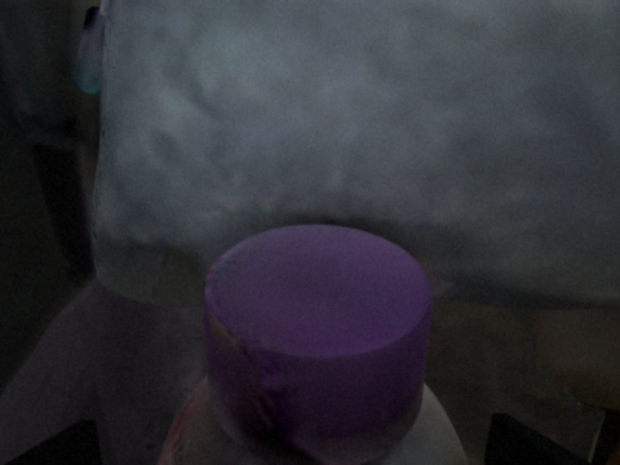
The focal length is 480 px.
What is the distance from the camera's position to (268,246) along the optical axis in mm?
106

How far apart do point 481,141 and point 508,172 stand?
0.010 metres

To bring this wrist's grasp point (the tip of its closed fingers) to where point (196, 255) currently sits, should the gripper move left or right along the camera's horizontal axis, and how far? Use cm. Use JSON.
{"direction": "left", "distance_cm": 3.0}

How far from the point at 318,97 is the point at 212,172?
0.112 feet

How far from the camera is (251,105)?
0.370 feet

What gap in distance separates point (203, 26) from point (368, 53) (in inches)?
1.54

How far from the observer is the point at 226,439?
0.324 ft

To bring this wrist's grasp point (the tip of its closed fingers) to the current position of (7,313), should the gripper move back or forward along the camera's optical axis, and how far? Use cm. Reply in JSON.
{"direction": "forward", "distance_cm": 18.1}

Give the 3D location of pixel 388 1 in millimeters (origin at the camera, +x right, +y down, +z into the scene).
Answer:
(16, -47, 97)

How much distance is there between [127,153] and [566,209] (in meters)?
0.109

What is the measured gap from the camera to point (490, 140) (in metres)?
0.103

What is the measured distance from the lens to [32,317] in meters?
0.312

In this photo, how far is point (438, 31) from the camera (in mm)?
96

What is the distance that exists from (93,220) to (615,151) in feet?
0.457

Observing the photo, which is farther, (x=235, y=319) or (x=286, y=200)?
(x=286, y=200)

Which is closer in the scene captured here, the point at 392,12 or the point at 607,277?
the point at 392,12

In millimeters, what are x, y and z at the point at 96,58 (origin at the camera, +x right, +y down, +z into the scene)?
(-82, -67, 181)

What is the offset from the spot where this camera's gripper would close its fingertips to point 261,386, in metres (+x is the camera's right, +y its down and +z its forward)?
(-0.005, -0.020, -0.025)

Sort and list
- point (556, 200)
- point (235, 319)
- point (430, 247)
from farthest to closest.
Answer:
point (430, 247), point (556, 200), point (235, 319)

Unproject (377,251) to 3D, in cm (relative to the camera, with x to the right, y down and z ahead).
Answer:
(1.5, 0.4, 10.5)

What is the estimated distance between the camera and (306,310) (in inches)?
3.43

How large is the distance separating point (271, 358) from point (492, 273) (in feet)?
0.294

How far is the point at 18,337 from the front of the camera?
301 mm

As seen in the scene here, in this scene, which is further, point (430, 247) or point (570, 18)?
point (430, 247)

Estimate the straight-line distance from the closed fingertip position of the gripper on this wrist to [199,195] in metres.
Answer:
0.065

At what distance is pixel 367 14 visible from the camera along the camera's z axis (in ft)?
0.325

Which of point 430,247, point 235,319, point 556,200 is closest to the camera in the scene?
point 235,319
